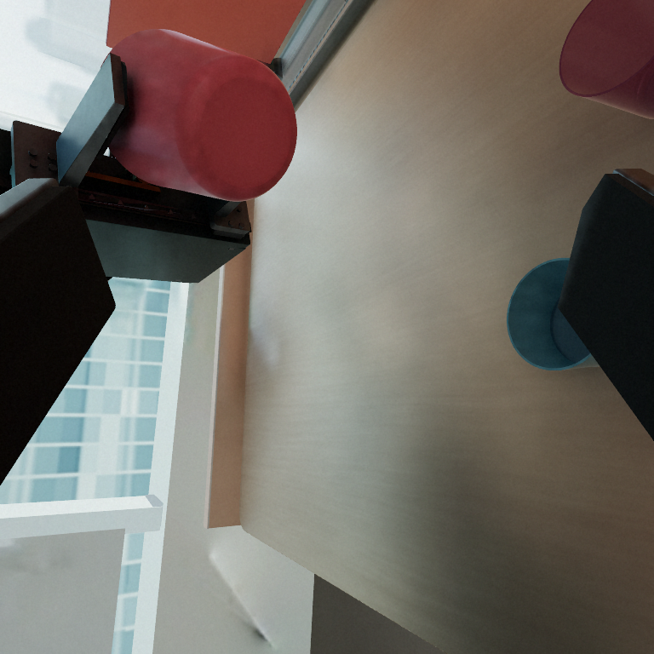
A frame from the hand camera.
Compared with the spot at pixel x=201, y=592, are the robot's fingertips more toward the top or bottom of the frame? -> top
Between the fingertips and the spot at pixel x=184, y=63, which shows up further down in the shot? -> the fingertips
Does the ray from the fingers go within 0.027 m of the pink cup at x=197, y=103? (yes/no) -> no
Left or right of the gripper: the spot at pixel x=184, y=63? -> left
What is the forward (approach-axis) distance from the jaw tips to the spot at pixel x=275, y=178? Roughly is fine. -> 0.13 m
